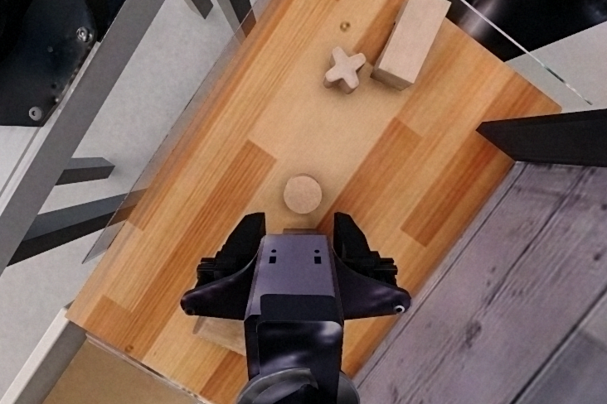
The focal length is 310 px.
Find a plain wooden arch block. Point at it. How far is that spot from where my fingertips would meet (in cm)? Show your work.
Where the fingertips would meet: pixel (296, 230), depth ≈ 19.8 cm
Plain wooden arch block: pixel (417, 14), depth ≈ 21.5 cm
Forward = object depth - fingertip depth = 21.5 - 19.8 = 1.7 cm
Right of the fingertips ≈ 8.4 cm
Down from the fingertips ≈ -14.8 cm
Straight-line distance = √(forward² + right² + down²) = √(1.7² + 8.4² + (-14.8)²) = 17.1 cm
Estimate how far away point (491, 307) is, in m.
0.192
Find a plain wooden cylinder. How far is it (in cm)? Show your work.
Location: (303, 192)
Edge pixels: (302, 173), (302, 213)
Apparent span = 213 - 173 = 40 px
Actual span ≈ 3.1 cm
Distance = focal length × actual span / apparent span = 310 × 3.1 / 40 = 24.0 cm
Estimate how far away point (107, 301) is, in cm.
26.9
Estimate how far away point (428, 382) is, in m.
0.201
